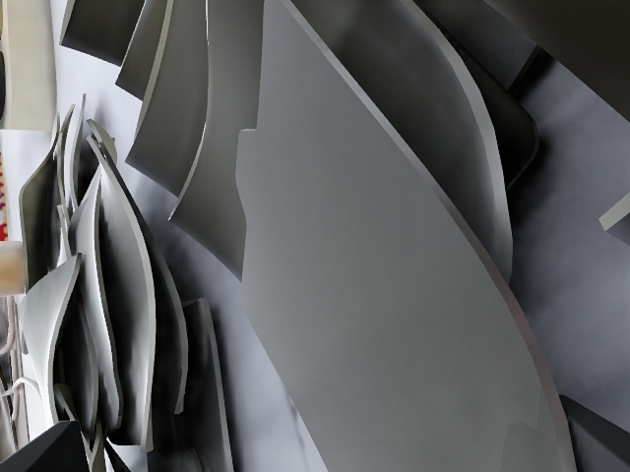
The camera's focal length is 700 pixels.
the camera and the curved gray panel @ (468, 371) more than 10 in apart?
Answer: No.
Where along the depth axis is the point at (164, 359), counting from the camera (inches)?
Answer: 12.6
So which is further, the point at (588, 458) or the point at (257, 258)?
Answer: point at (257, 258)
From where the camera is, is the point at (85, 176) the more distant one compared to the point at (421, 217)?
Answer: Yes.
